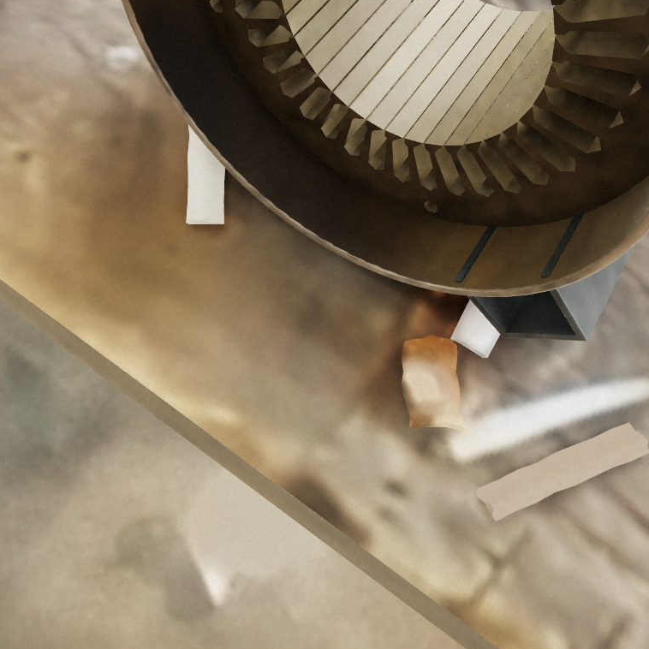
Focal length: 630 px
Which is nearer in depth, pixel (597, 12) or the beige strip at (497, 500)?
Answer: pixel (597, 12)
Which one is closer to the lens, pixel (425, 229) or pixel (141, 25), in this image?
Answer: pixel (141, 25)
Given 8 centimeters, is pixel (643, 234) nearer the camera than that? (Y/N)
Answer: N
